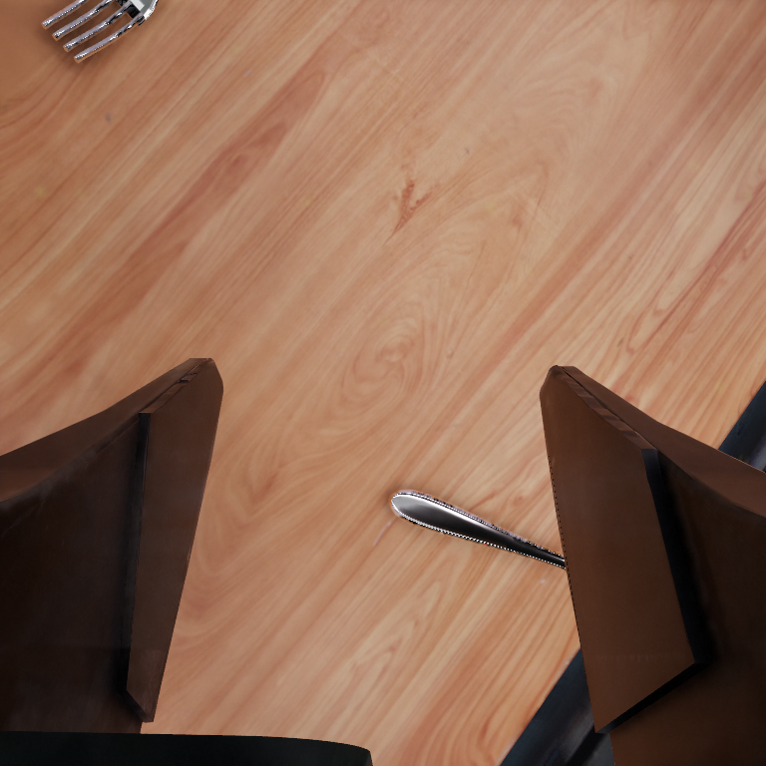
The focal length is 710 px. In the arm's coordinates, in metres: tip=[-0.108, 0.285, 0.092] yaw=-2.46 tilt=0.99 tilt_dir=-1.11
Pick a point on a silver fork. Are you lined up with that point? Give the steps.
Silver fork: pixel (132, 6)
Going straight down, the gripper lands at: (264, 355)
Offset right in the picture ≈ -0.052 m
Offset up in the picture ≈ 0.131 m
Picture right, in the arm's axes = (cos(yaw), sin(yaw)) = (cos(-2.46), sin(-2.46)) = (-0.777, -0.630)
Picture up, in the arm's axes = (-sin(yaw), cos(yaw)) = (0.630, -0.777)
Move = offset right × picture right + offset up × picture up = -0.052 × (-0.777, -0.630) + 0.131 × (0.630, -0.777) = (0.123, -0.069) m
Goal = tip + move = (-0.108, 0.285) + (0.123, -0.069) = (0.015, 0.216) m
Distance to move = √(0.123² + (-0.069)²) = 0.141 m
Lined up (within 0.02 m)? 0.141 ≥ 0.02, so no
